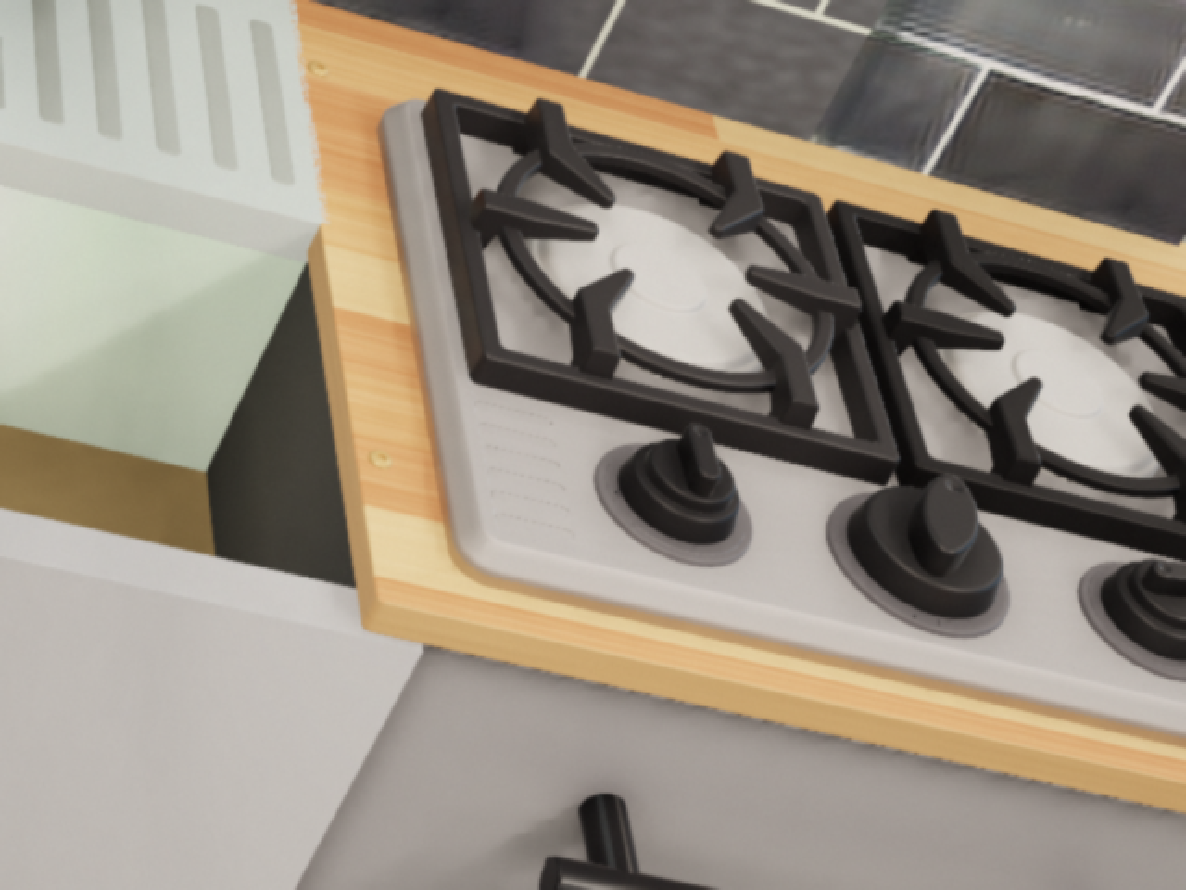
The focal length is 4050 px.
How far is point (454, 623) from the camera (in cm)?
109.9
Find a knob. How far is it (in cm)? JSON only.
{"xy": [695, 507], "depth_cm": 114.1}
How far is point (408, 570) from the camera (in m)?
1.105
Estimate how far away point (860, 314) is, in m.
1.269
